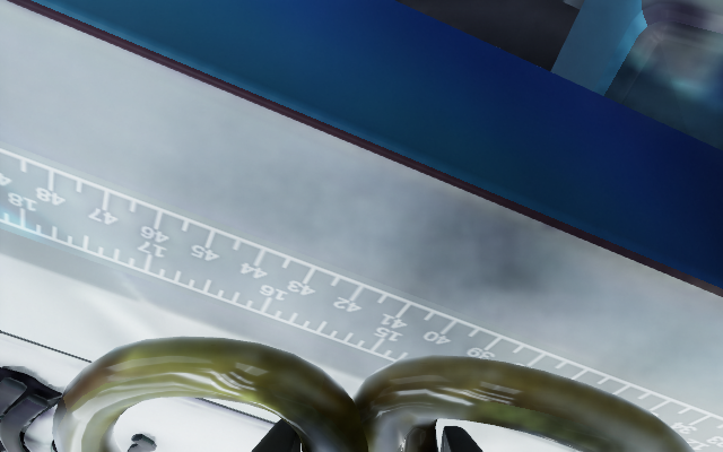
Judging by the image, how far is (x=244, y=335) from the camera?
166 mm

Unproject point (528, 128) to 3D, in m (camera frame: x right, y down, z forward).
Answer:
(0.029, -0.017, 0.126)

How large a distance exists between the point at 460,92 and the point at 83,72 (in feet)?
0.20

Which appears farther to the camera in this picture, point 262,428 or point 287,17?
point 262,428

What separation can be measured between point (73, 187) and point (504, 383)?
3.41 inches

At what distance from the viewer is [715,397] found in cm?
15.0

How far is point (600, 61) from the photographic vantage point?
166 mm

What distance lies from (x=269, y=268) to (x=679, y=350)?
0.08 m

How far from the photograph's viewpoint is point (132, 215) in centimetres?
13.7

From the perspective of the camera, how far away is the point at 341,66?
0.385ft

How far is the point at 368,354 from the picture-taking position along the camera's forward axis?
6.38 inches

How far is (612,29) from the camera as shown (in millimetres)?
162

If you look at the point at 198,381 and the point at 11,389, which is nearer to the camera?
the point at 198,381

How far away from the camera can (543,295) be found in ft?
0.44

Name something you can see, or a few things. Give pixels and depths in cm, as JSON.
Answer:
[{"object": "yellow handled scissors", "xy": [255, 380], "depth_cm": 9.2}]

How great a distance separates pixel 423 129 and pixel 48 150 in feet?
0.21

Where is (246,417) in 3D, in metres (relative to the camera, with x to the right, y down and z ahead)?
(-0.032, 0.053, 0.202)

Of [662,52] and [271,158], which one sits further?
[662,52]
